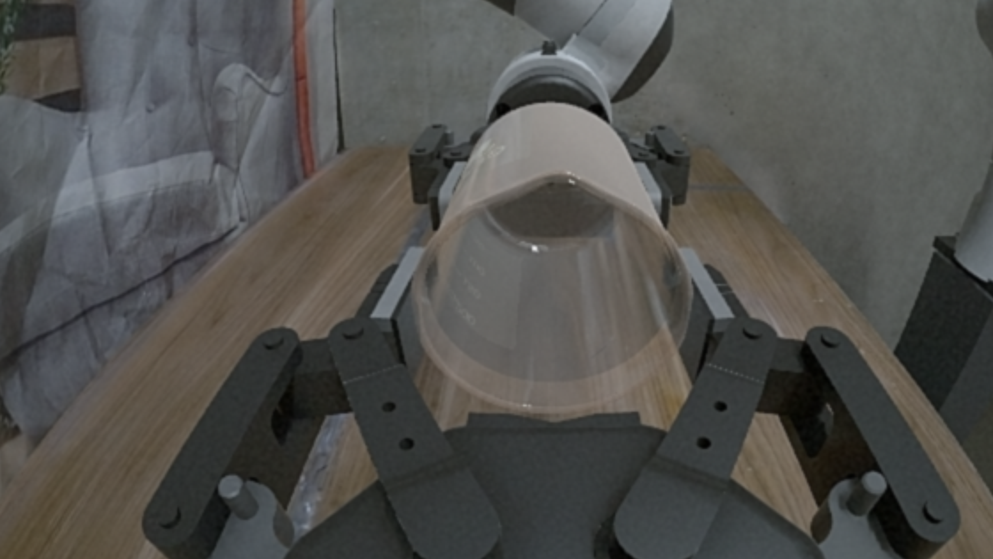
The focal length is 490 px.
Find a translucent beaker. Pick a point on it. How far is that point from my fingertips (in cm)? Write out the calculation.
Where the fingertips would meet: pixel (550, 272), depth ~ 14.6 cm
Translucent beaker: pixel (536, 258), depth ~ 21.1 cm
Forward = object depth - fingertip depth = 21.1 - 14.6 = 6.5 cm
Right of the fingertips ~ -0.6 cm
Down from the fingertips ~ 0.0 cm
Total distance = sqrt(forward**2 + right**2 + down**2) = sqrt(6.5**2 + (-0.6)**2 + 0.0**2) = 6.5 cm
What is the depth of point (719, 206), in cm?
66.2
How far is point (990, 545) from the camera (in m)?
0.17
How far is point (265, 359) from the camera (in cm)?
9.0
